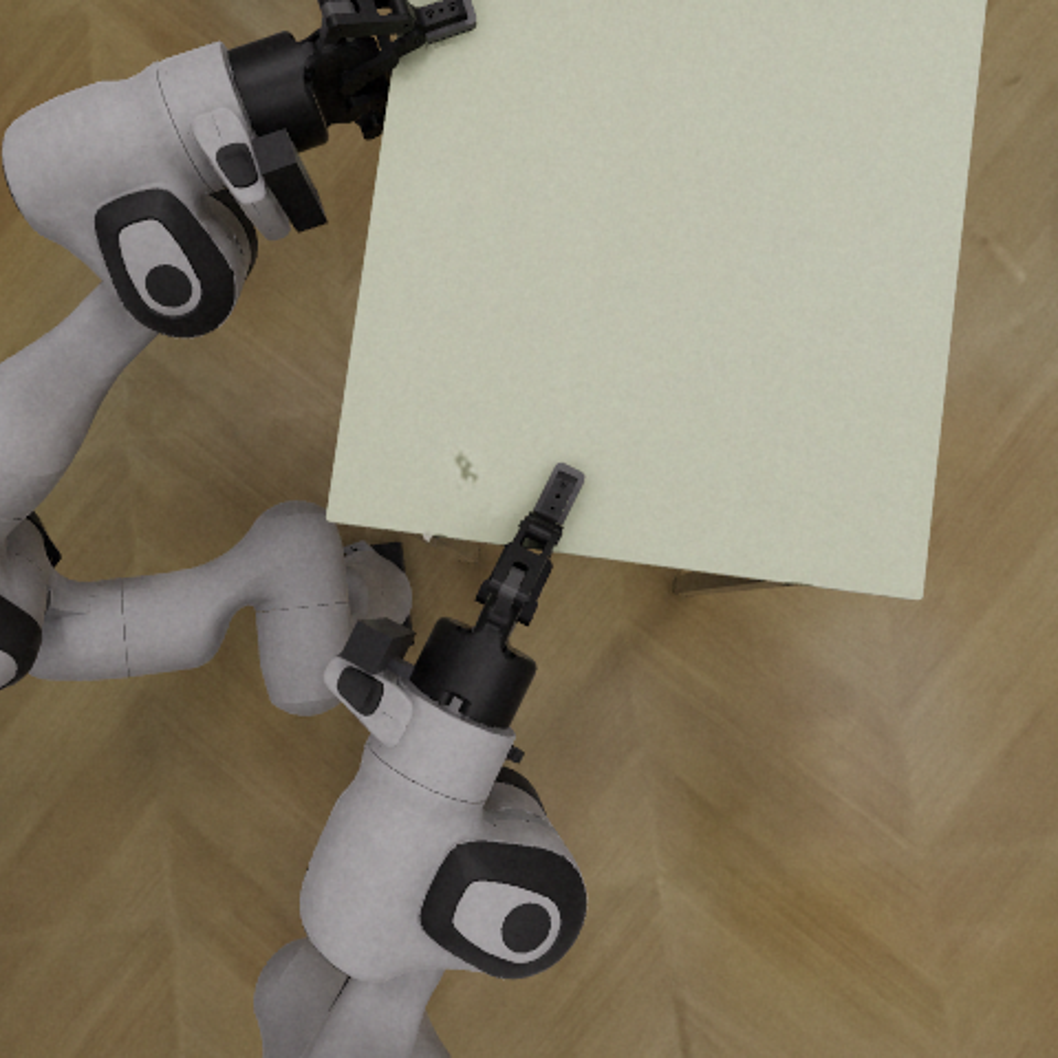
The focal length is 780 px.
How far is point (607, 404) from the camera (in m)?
0.526
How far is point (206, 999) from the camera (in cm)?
128.4
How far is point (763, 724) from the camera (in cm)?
123.5
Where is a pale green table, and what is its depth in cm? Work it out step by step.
Pixel: (715, 402)
Opposite edges: (366, 248), (954, 311)
Size in the image = sqrt((954 - 366)^2 + (311 - 248)^2) = 591 px
True size ≈ 39.5 cm
Depth = focal length * true size / size in the image = 780 * 39.5 / 591 = 52.1 cm
